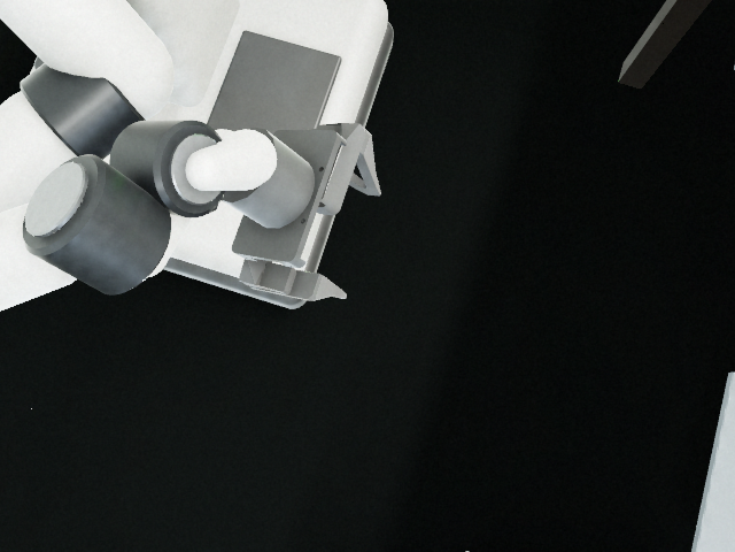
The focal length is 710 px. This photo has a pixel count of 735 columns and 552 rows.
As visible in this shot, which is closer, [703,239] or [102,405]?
[102,405]

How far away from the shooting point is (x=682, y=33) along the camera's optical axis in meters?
1.063

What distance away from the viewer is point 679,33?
3.496 ft

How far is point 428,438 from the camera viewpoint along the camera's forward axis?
1.074 metres

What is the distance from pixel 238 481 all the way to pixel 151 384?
0.201 m

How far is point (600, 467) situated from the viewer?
107.0cm

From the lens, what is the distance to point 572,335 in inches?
43.99

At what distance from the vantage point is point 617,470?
1069mm

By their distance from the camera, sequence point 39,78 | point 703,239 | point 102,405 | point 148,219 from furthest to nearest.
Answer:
point 703,239
point 102,405
point 39,78
point 148,219

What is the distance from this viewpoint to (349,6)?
102.7 cm

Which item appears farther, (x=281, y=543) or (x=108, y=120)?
(x=281, y=543)

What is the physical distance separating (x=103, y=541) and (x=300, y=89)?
715mm

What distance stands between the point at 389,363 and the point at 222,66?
507 millimetres

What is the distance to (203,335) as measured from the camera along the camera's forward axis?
1105 millimetres

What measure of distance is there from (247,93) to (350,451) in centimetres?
54.4

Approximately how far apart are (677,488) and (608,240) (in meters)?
0.387

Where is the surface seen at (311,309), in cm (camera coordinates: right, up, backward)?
(-8.8, -5.4, -111.8)

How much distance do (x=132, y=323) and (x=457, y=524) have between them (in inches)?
23.00

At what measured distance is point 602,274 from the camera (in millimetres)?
1142

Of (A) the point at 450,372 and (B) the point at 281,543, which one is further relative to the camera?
(A) the point at 450,372

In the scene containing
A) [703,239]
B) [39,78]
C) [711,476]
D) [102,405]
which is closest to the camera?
[39,78]

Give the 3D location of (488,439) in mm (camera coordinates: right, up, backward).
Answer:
(182, -247, -1076)

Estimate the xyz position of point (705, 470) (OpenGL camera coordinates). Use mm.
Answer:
(501, -289, -1072)
